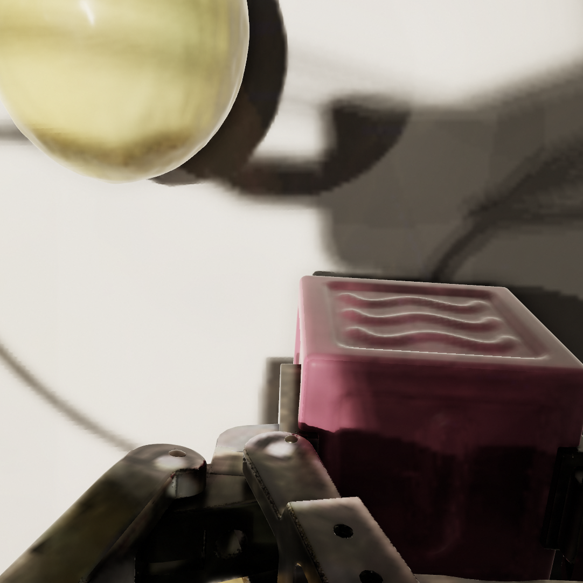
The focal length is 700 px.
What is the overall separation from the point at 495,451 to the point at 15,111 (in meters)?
0.11

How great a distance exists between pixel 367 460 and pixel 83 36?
90 mm

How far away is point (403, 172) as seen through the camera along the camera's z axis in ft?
0.58

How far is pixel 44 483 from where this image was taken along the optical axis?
0.668 feet

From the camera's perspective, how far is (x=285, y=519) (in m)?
0.10

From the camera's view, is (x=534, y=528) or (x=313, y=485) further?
(x=534, y=528)

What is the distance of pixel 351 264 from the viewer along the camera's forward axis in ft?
0.60

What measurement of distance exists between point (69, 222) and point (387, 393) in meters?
0.10

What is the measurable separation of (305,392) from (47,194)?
0.308 ft

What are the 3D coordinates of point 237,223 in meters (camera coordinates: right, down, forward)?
(-0.014, -0.017, 0.180)

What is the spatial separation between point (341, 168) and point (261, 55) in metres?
0.03

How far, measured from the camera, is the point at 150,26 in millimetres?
119

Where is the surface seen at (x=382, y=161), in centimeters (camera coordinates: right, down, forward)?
(2.3, -3.3, 17.6)

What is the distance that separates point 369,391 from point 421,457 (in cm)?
1.7

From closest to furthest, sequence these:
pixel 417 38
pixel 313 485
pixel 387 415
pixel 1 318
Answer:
pixel 313 485 → pixel 387 415 → pixel 417 38 → pixel 1 318

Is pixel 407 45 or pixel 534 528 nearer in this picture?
pixel 534 528

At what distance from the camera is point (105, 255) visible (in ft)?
0.60

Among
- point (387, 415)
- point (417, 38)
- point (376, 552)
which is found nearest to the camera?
point (376, 552)

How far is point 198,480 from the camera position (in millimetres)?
110

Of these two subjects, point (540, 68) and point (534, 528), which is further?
point (540, 68)

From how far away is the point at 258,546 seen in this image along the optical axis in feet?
0.38

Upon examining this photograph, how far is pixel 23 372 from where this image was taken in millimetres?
193

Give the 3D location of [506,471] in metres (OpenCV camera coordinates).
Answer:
(0.040, 0.034, 0.131)
